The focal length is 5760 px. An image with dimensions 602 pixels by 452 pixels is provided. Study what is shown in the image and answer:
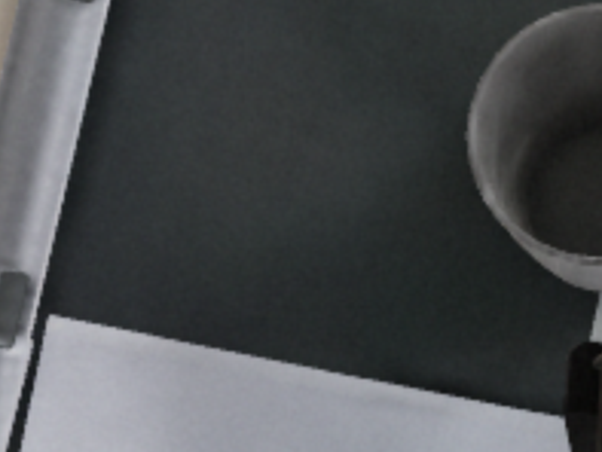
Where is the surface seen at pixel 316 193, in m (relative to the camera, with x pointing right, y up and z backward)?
(0.005, 0.011, -1.917)

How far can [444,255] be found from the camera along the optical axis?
1.911m

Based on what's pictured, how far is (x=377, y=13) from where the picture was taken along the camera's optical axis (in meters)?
1.929

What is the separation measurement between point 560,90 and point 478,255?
6.7cm

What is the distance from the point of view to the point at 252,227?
1.916m

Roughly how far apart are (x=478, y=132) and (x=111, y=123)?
0.157 m

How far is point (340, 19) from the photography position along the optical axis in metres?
1.929

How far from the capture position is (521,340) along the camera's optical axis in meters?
1.904

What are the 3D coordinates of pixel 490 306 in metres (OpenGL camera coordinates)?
(0.063, -0.027, -1.906)

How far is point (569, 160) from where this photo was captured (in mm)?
1911

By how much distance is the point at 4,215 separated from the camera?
1.915 m

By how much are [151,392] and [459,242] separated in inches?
4.48

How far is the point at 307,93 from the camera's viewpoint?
1924 mm

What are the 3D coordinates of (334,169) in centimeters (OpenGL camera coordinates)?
(1.1, 1.9, -191.8)

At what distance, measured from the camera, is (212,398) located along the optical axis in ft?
6.238
